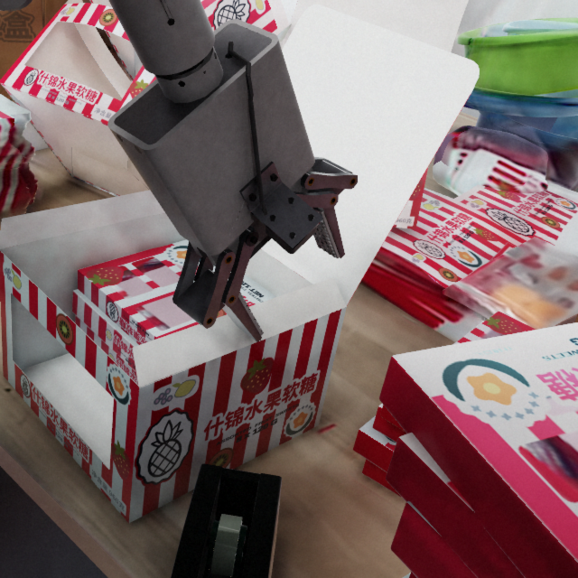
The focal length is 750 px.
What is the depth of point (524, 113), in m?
1.158
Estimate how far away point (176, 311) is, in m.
0.645
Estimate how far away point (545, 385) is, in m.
0.284
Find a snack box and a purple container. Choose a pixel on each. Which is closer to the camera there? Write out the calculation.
Snack box: pixel (442, 496), depth ≈ 26.1 cm
Purple container: pixel (502, 154), depth ≈ 117.5 cm
Depths: 26.1 < 117.5
Closer to the camera: snack box
